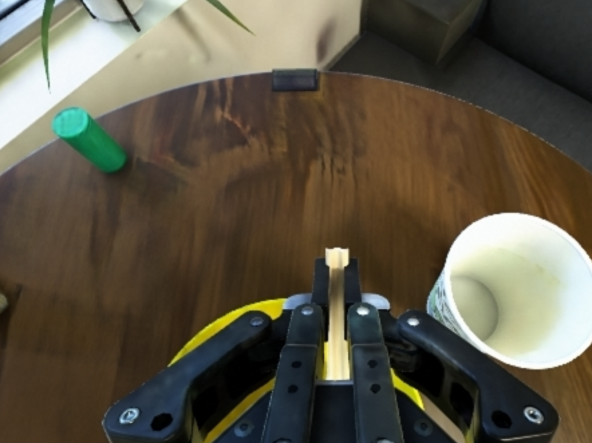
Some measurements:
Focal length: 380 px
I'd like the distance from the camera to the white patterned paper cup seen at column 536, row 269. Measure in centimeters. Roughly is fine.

~24 centimeters

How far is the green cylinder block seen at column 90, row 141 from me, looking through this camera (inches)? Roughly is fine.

~13 inches

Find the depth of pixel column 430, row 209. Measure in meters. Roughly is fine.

~0.34 meters

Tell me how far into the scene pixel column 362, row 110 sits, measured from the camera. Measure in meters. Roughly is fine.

~0.38 meters

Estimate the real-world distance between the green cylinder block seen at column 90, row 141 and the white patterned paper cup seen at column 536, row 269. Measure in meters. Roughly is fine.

~0.36 meters

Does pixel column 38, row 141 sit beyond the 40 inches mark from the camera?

no

